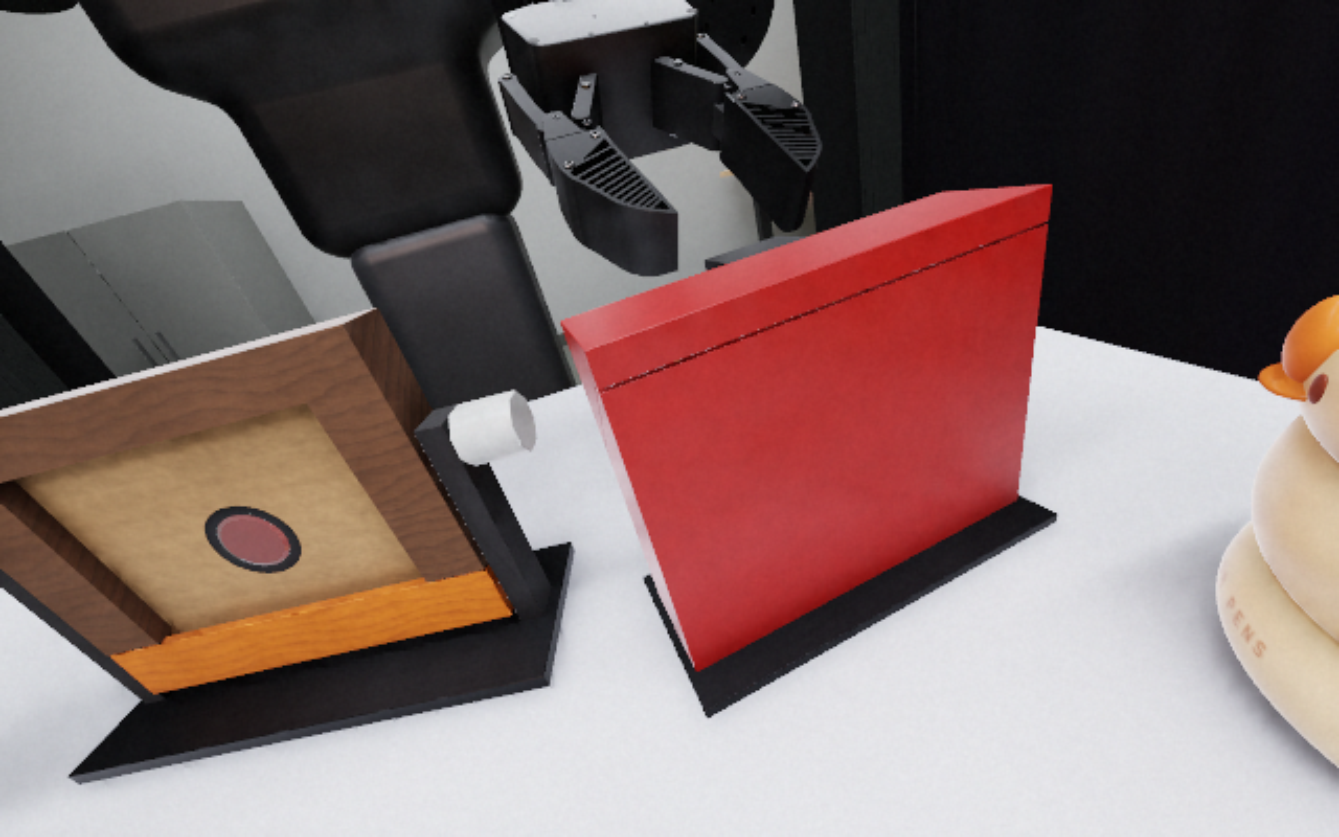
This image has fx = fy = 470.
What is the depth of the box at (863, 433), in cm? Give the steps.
Real size ≈ 12.8 cm
Opposite edges: (800, 236), (917, 600)
Size in pixels = √((917 - 800)² + (600 - 236)²) = 382 px
Distance from the camera = focal length × real size / size in pixels = 470 × 12.8 / 382 = 15.7 cm
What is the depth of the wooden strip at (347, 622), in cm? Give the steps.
Real size ≈ 15.9 cm
Opposite edges: (127, 671), (501, 589)
Size in pixels = √((501 - 127)² + (671 - 589)²) = 383 px
Distance from the camera = focal length × real size / size in pixels = 470 × 15.9 / 383 = 19.5 cm
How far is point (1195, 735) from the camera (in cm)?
11.5
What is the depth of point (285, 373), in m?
0.14
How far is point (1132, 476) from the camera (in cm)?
18.9
